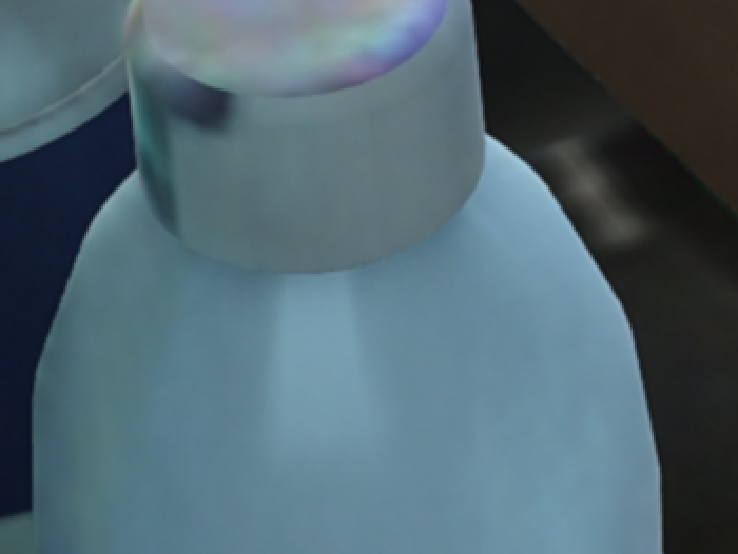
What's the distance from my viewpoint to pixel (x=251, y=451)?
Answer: About 0.378 meters
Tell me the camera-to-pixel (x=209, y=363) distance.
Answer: About 0.378 meters
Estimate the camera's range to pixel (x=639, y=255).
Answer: About 0.628 meters
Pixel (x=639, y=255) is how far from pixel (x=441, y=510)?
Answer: About 0.251 meters
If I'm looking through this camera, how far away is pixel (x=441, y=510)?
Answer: About 0.381 meters
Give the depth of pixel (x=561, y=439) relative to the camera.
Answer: About 0.387 meters
